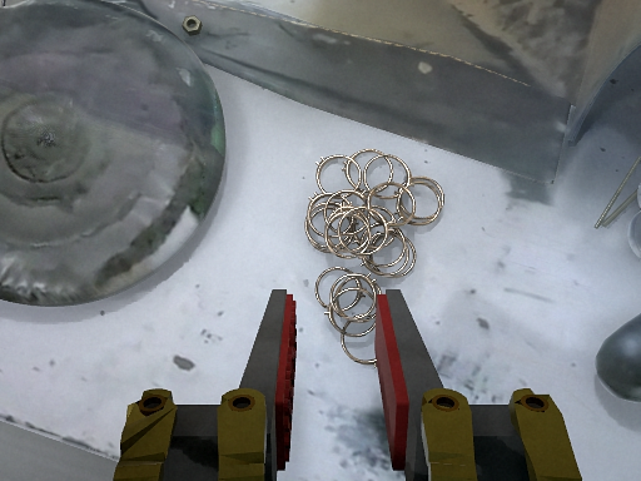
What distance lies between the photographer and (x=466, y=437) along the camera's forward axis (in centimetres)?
12.5

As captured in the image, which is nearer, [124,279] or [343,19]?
[124,279]

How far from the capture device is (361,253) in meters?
0.233

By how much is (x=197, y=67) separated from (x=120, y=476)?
0.572 ft

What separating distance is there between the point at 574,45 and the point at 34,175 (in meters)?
0.235

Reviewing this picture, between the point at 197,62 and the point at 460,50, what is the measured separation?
11.7 centimetres

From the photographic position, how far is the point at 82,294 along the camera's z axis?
229 millimetres

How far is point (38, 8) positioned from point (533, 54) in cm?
21.4

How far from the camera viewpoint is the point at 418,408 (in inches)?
5.53

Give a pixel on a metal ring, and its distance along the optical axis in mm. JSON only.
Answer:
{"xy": [333, 217], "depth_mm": 237}

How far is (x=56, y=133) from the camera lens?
239 mm

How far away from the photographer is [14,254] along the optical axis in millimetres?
228

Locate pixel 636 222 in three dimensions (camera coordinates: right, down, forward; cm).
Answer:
(12.7, -0.7, 24.7)

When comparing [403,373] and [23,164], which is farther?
[23,164]

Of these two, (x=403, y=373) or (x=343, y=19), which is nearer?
(x=403, y=373)

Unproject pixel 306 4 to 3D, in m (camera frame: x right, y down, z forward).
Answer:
(-0.007, -0.107, 0.277)

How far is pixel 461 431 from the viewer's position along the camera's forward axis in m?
0.126

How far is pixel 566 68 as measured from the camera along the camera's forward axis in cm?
27.1
